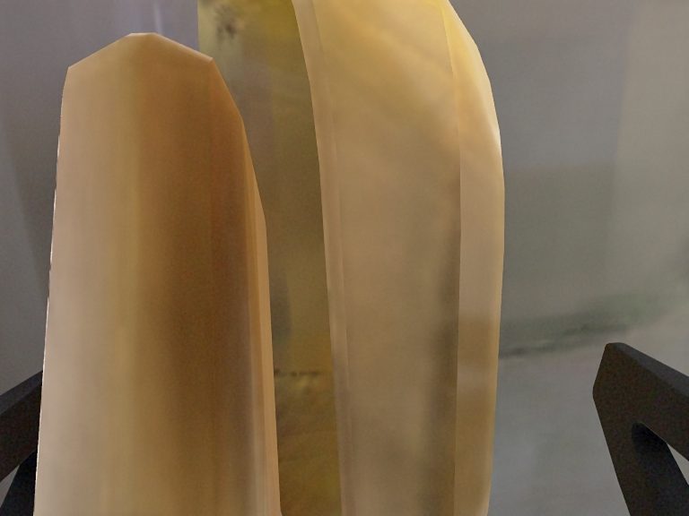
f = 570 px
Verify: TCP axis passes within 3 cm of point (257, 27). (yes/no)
No
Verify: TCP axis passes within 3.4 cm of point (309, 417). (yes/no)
No
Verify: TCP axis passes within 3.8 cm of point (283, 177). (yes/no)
Yes
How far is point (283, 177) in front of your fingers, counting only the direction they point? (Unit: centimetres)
7.5
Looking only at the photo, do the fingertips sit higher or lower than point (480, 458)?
Higher
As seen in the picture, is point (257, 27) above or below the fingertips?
Above
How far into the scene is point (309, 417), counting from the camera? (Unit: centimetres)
17.1
